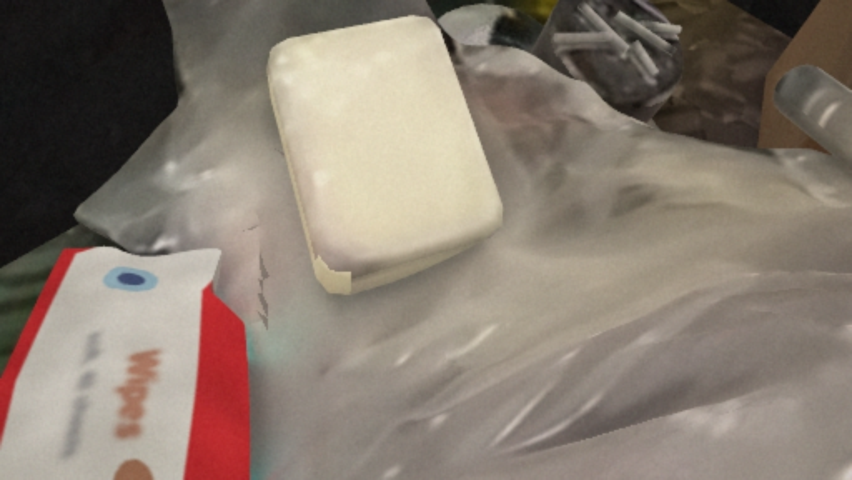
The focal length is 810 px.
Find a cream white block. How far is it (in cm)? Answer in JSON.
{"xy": [411, 127], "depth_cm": 35.0}
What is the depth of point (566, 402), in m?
0.248
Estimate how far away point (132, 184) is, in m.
0.383
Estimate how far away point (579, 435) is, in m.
0.235
